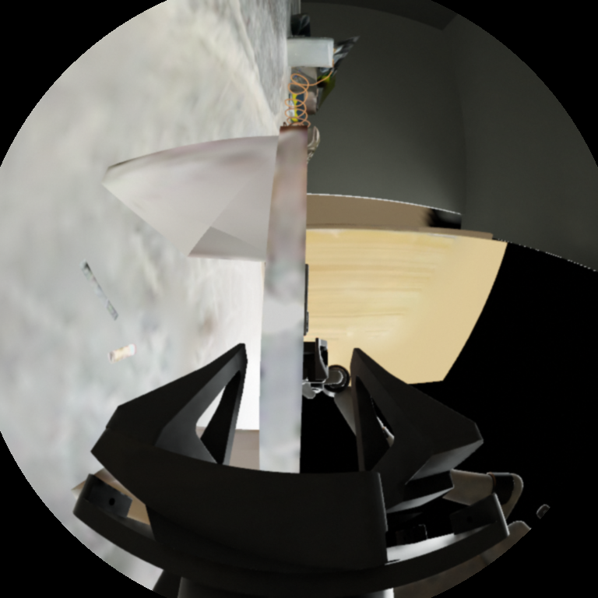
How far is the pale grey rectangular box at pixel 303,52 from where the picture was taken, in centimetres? About 84.0cm
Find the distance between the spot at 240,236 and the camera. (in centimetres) About 27.1cm
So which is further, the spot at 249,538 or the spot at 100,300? The spot at 100,300
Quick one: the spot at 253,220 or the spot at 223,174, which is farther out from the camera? The spot at 253,220
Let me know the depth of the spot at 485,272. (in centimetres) About 89.7cm
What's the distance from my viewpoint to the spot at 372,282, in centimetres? About 100.6cm
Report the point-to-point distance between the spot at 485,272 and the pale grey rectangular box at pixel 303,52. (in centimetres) About 176.5cm
